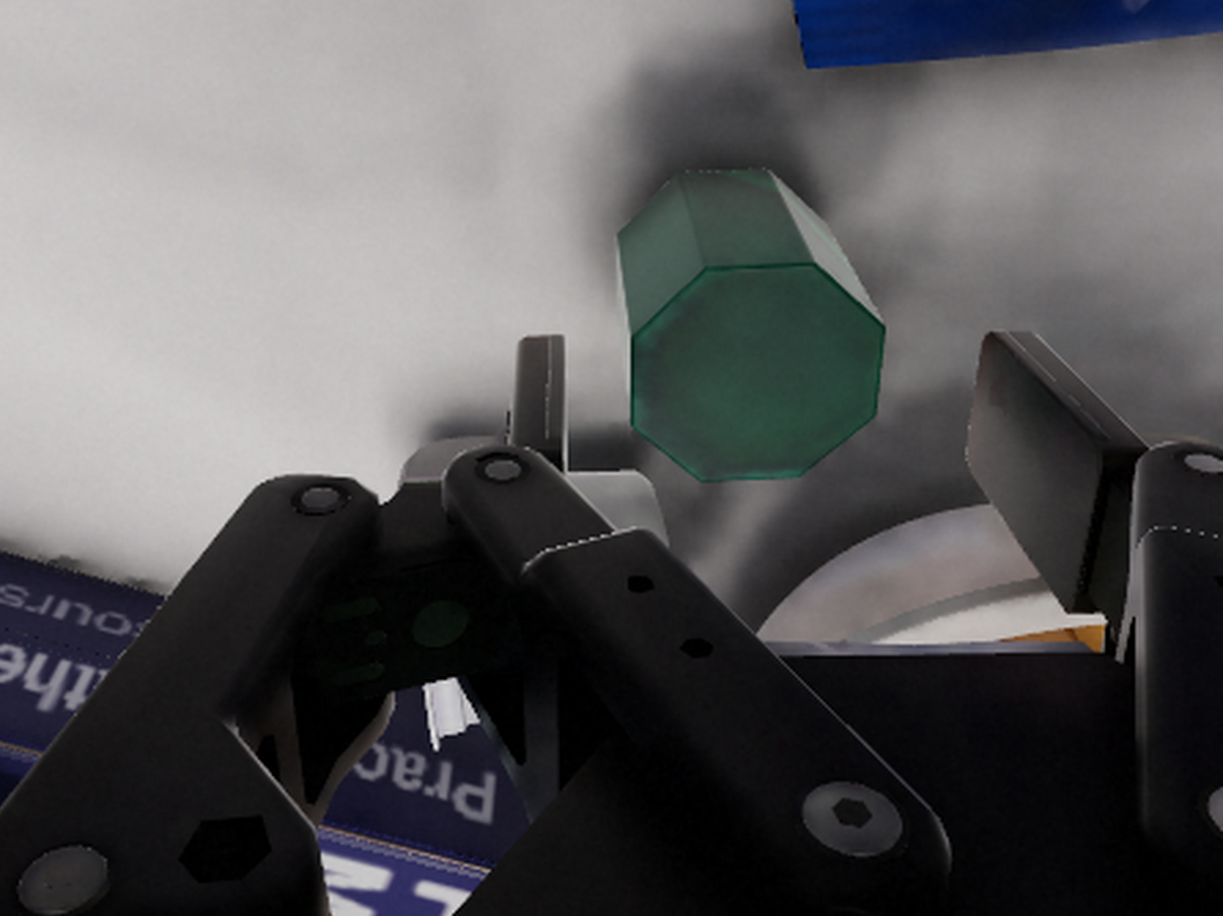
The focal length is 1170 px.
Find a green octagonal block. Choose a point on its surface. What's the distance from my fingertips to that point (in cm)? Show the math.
Where the fingertips would meet: at (763, 380), depth ≈ 17.1 cm
Green octagonal block: at (769, 379), depth ≈ 17.4 cm
Ahead = object depth - fingertip depth = 17.4 - 17.1 = 0.3 cm
Right of the fingertips ≈ 0.1 cm
Down from the fingertips ≈ 0.0 cm
Total distance = √(ahead² + right² + down²) = √(0.3² + 0.1² + 0.0²) = 0.3 cm
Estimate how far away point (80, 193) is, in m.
0.206
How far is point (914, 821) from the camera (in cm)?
7.1
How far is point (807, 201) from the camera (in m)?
0.204
